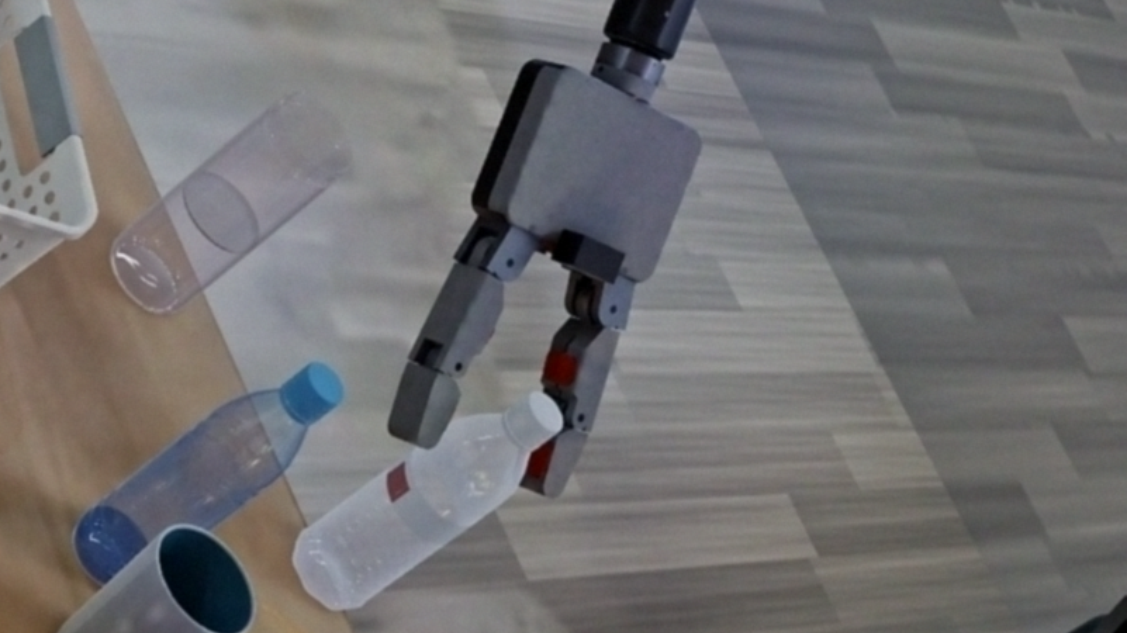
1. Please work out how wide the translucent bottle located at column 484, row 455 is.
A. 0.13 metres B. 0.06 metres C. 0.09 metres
B. 0.06 metres
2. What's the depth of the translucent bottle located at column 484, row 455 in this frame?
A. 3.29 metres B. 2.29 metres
B. 2.29 metres
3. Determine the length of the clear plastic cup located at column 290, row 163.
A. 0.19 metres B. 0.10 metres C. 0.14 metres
A. 0.19 metres
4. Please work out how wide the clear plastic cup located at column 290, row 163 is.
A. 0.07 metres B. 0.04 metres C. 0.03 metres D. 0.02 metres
A. 0.07 metres
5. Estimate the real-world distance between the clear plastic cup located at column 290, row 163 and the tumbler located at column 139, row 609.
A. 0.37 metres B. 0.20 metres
A. 0.37 metres
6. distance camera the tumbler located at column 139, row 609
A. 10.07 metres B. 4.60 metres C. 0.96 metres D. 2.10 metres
D. 2.10 metres
